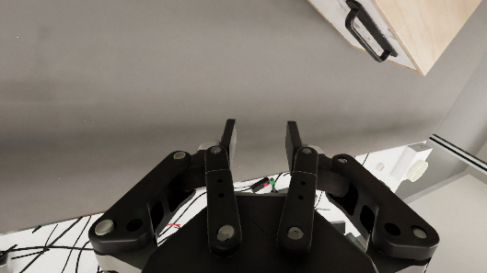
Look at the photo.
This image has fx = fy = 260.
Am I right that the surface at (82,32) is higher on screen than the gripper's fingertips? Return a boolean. true
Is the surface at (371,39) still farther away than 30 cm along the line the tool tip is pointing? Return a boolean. true
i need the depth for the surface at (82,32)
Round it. 37 cm
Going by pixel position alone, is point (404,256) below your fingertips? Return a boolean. true
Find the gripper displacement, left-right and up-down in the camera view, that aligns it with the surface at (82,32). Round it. left by 26 cm, then up by 3 cm
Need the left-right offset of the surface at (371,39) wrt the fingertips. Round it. right by 24 cm
